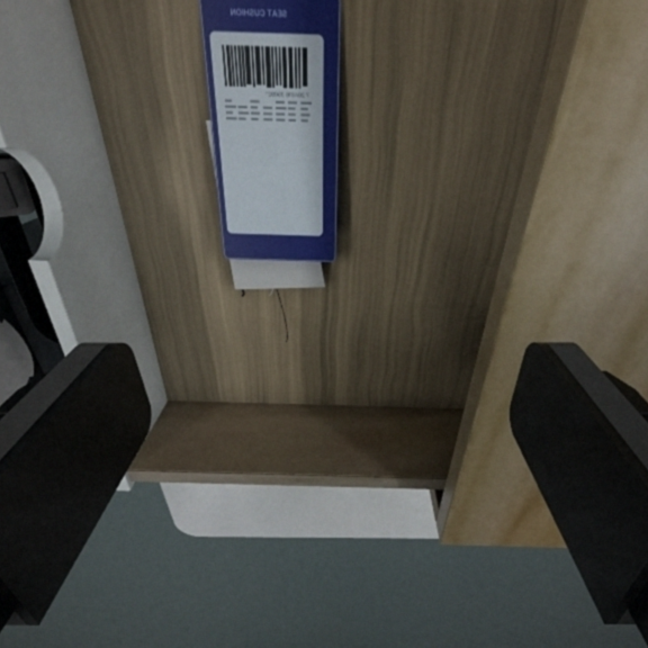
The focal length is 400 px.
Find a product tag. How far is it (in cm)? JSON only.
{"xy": [277, 60], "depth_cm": 16.7}
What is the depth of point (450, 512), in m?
0.199
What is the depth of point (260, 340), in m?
0.243
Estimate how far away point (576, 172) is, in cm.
11.8
